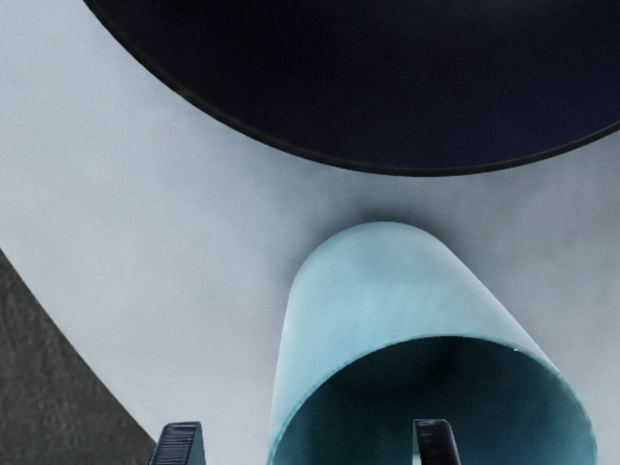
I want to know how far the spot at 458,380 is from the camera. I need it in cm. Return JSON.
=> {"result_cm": 30.8}
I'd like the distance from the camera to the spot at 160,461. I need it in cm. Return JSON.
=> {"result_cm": 17.4}
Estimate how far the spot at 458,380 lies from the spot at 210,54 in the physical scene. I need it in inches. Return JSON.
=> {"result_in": 5.2}
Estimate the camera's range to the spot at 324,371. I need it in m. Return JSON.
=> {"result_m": 0.220}
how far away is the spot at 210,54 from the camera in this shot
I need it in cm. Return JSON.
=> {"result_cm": 22.7}
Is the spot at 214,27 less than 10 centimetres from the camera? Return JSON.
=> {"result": false}
